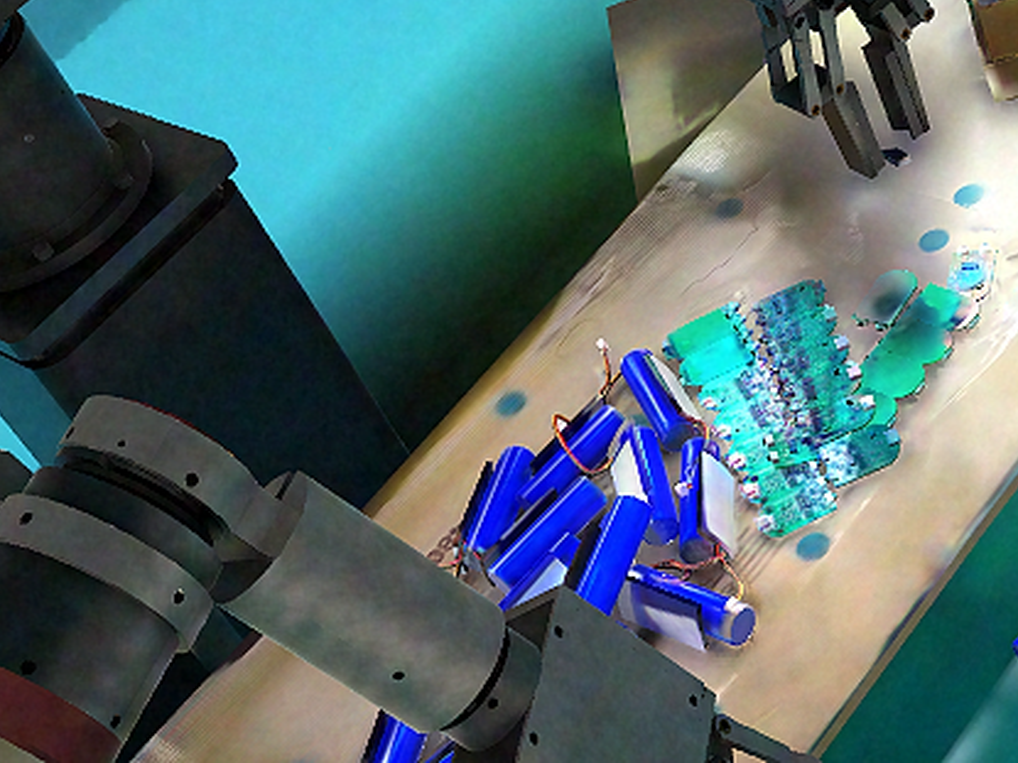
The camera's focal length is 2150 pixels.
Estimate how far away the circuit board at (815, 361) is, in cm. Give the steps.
True span ≈ 4.1 cm
Edges: (777, 378), (850, 347)
Apparent span = √((850 - 777)² + (378 - 347)²) = 79 px
Depth = focal length × true span / apparent span = 2150 × 4.1 / 79 = 111.6 cm
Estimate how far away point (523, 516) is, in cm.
106.6
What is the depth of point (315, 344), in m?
1.324
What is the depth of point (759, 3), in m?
1.121
